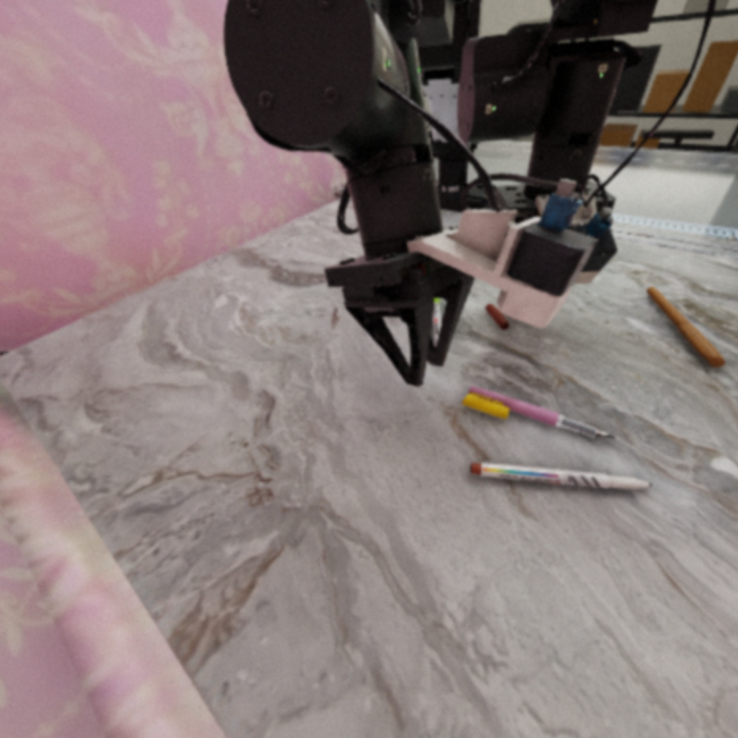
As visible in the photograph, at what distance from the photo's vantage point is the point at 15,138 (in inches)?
16.88

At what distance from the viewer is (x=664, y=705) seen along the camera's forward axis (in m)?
0.162

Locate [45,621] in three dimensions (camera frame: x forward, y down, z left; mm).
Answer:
(232, 154, 196)

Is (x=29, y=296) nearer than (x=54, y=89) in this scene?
No

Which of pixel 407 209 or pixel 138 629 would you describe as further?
pixel 138 629

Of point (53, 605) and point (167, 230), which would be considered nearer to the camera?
point (53, 605)

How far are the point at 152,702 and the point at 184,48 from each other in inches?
30.23

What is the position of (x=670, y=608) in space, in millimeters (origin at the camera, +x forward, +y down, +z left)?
(185, 141, -182)

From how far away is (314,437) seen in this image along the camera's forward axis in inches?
12.00

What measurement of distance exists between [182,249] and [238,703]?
2.131 feet

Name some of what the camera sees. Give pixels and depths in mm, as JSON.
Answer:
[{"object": "white pen", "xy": [583, 477], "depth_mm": 233}, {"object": "pink pen", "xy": [528, 409], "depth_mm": 279}]

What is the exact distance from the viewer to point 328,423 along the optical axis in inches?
12.34

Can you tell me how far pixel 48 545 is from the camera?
274 mm

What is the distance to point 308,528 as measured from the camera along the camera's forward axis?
0.251m

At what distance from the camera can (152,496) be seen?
28.8 cm

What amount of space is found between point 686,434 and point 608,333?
0.441 ft

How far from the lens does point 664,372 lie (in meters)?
0.297

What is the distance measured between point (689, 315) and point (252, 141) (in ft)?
2.542
